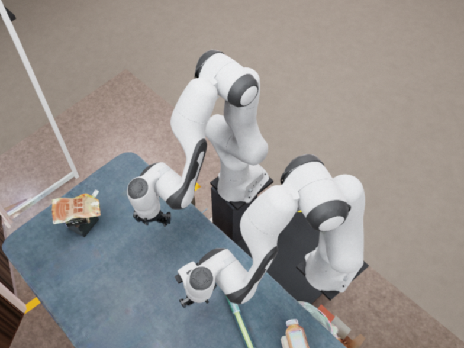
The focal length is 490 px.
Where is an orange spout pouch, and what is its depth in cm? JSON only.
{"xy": [88, 209], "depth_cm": 189.9}
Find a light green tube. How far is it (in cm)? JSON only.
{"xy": [235, 307], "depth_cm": 177.7}
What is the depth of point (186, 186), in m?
1.552
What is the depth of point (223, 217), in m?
2.182
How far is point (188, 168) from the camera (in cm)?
152.7
